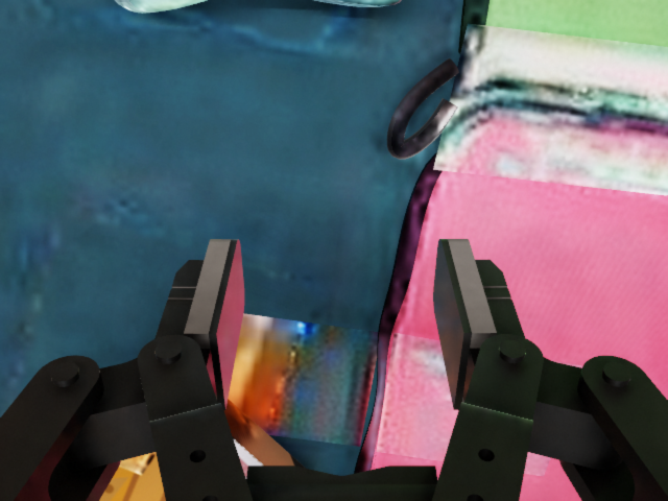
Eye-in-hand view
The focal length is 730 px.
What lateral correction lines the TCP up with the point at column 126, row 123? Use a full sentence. With respect to the gripper tips, the lateral displacement of the point at column 126, row 123 is 8.4 cm to the left.
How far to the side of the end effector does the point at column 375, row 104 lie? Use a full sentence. The horizontal offset in the image from the tool tip to the point at column 375, row 104 is 1.5 cm to the right.
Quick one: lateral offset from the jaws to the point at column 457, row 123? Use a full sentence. The lateral move that lines the hand up with the point at column 457, row 123 is 4.8 cm to the right.
